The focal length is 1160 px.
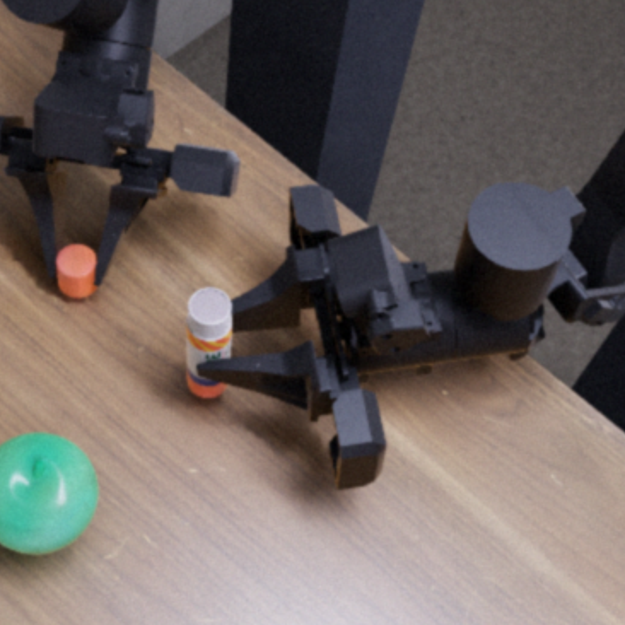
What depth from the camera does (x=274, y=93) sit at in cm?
124.9

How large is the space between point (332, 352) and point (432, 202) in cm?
126.9

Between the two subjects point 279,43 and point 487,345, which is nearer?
point 487,345

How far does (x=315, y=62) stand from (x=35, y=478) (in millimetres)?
639

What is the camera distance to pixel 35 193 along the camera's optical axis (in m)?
0.746

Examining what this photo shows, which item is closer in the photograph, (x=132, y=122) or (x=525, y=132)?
(x=132, y=122)

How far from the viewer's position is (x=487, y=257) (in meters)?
0.626

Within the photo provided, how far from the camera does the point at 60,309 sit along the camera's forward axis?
0.783m

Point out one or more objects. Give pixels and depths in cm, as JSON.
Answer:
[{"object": "orange glue stick cap", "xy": [70, 265], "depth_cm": 76.3}, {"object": "green toy apple", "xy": [35, 485], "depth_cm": 64.6}]

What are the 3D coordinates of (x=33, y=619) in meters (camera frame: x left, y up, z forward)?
(0.166, -0.182, 0.677)

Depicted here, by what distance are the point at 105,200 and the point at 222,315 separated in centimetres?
20.9

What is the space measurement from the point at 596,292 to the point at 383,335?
0.138 m

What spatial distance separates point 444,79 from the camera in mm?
2079

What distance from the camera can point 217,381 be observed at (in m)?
0.708

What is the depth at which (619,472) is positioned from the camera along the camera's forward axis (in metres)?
0.767

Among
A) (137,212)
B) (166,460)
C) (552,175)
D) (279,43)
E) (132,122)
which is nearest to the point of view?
(132,122)

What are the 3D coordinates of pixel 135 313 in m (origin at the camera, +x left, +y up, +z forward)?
(0.120, -0.001, 0.788)

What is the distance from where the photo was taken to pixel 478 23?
84.87 inches
